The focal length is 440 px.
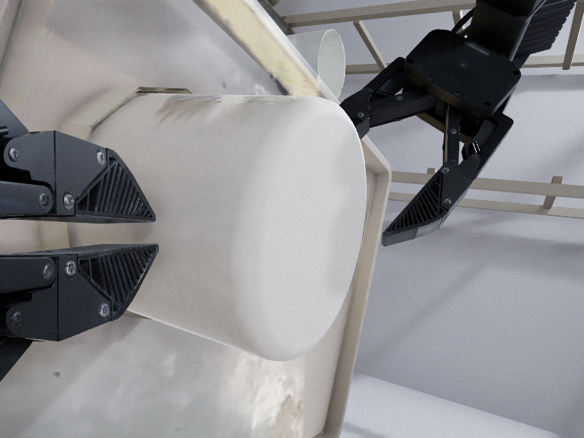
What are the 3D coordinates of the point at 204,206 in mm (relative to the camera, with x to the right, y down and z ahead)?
(-38, -5, 191)

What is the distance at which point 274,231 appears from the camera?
0.192 m

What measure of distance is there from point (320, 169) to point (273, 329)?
8.3 centimetres

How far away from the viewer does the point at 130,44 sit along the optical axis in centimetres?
28.2

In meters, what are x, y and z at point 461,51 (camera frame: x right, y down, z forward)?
(0.131, -0.130, 0.341)

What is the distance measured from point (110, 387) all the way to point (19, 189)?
0.243 m

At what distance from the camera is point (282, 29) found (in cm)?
147.2

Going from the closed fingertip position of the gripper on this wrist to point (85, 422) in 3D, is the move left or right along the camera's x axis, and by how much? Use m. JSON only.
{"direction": "left", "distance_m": 0.066}

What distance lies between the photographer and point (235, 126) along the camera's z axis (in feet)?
0.668

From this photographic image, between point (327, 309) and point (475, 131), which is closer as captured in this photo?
point (327, 309)

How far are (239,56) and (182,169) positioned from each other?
21.9 cm

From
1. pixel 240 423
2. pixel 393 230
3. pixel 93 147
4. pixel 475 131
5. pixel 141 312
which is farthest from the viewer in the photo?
pixel 240 423

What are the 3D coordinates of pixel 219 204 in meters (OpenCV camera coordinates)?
(-0.031, -0.006, 0.187)

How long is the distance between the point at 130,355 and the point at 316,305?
15.9 centimetres

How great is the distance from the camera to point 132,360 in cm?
32.1

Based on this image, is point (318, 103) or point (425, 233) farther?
point (425, 233)

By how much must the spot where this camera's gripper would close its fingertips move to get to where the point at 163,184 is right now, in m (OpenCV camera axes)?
(0.013, -0.023, 0.011)

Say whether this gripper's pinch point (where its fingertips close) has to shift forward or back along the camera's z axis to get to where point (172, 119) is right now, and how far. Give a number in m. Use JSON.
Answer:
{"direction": "forward", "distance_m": 0.031}

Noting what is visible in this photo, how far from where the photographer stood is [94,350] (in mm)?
290

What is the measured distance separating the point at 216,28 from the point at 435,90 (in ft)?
0.594

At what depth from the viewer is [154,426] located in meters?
0.353

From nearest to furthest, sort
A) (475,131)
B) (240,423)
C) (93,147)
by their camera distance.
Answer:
(93,147), (475,131), (240,423)

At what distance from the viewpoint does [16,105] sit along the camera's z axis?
0.738 ft

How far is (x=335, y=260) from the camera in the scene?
26.3 centimetres

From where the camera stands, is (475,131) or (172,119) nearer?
(172,119)

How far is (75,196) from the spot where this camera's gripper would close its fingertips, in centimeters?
6.4

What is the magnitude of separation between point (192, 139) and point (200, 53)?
0.534ft
